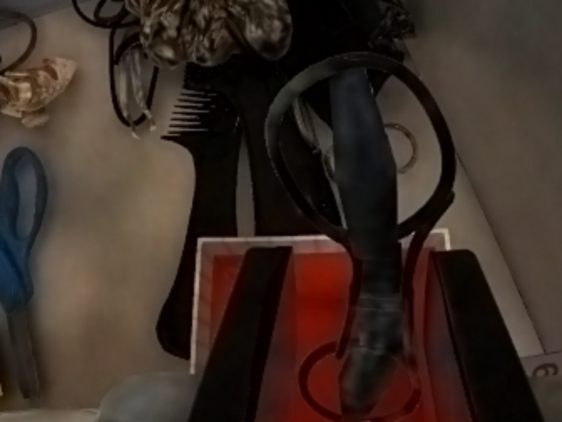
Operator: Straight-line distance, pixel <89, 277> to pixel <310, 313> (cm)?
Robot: 11.0 cm
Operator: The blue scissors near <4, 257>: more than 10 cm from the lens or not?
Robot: Yes
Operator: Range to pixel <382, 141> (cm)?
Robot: 6.6 cm
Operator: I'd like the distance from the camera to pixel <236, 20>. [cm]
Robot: 23.3 cm
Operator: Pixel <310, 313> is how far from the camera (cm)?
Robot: 22.2 cm
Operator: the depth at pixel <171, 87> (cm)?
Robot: 28.0 cm
